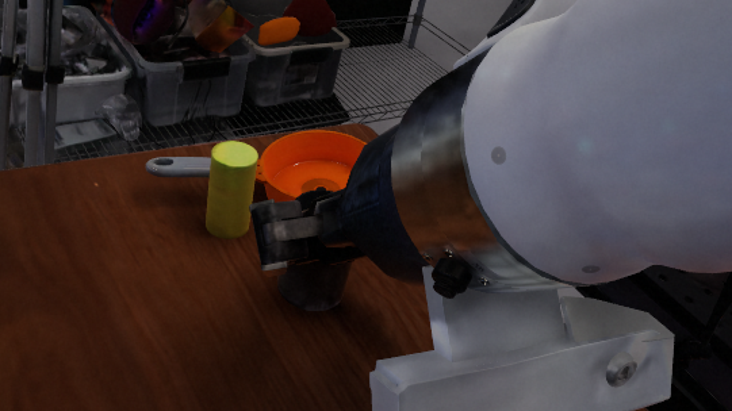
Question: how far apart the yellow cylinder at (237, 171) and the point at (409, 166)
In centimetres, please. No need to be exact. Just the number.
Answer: 22

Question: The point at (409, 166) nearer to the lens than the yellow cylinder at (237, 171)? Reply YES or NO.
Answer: YES

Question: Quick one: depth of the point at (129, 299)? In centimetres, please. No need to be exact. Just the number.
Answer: 41

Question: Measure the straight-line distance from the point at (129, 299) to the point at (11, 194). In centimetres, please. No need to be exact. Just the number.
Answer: 13

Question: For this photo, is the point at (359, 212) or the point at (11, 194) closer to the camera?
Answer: point at (359, 212)

